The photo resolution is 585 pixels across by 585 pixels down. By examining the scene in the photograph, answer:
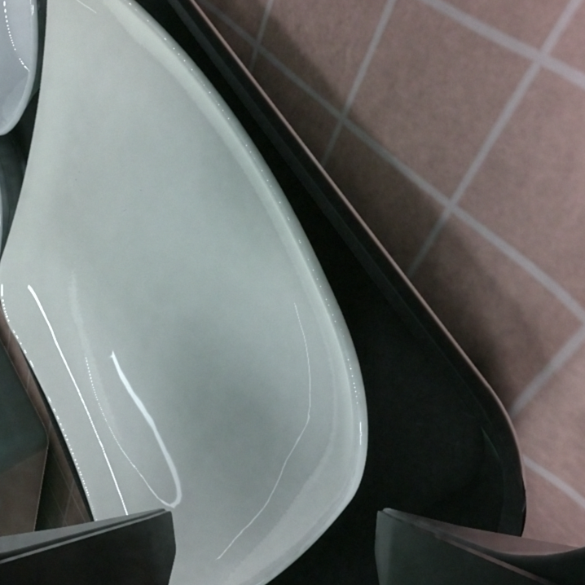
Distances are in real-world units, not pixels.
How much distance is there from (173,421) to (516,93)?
19.3 centimetres

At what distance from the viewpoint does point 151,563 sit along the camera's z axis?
0.096 meters

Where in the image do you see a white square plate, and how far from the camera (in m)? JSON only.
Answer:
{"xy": [157, 302], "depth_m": 0.243}

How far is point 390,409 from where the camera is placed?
0.167 meters

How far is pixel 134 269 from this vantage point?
255 millimetres

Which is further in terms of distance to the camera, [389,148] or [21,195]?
[21,195]

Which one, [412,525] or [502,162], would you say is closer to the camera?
[412,525]

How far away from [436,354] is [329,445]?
0.054m

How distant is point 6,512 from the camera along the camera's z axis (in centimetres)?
44.4

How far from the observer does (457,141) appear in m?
0.142

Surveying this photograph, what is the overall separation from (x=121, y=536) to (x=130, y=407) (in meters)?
0.210

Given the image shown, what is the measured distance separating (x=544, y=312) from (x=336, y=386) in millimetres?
61

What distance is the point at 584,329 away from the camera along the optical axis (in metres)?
0.123

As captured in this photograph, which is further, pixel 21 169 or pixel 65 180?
pixel 21 169

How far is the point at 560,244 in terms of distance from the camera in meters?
0.127

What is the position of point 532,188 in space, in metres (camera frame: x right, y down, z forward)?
(0.057, -0.025, 0.130)

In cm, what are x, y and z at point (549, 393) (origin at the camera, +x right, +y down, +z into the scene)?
(6.1, 2.4, 13.0)

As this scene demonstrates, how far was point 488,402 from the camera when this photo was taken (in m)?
0.122
